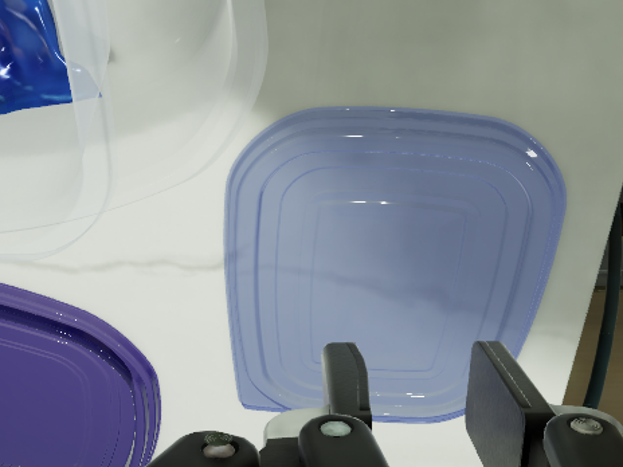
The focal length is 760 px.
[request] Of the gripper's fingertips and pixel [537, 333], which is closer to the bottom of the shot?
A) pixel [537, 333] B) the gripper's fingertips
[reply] B)
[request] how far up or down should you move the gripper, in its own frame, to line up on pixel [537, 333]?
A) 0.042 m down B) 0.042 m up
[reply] A)
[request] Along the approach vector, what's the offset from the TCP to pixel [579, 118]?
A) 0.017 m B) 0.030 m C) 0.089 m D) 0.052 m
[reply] C)
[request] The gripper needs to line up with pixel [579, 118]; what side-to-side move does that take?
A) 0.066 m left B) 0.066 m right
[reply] B)
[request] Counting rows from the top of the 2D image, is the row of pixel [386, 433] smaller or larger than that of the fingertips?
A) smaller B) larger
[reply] B)
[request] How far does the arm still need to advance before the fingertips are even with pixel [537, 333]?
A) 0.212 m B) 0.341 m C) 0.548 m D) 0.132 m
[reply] D)
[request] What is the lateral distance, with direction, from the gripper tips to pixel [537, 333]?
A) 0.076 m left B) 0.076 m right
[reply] B)
